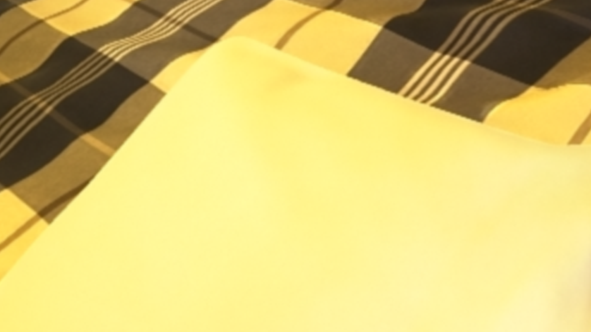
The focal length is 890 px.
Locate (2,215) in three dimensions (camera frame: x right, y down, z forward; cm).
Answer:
(-23.6, 4.1, 75.0)

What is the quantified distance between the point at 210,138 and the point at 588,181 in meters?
0.241

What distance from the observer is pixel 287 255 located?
46.3 centimetres

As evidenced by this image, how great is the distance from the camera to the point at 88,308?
489mm

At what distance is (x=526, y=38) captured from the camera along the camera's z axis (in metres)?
0.676

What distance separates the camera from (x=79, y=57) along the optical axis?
90.3 cm

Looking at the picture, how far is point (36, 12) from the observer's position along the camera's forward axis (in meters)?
1.024

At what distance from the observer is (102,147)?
0.777 m

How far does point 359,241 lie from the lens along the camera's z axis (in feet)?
1.497

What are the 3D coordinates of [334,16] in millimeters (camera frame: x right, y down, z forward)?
(35, -132, 794)

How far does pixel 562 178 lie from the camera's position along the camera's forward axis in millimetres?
441

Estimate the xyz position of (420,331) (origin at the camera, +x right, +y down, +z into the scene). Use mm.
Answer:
(57, 76, 406)

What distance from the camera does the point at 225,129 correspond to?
0.568 m
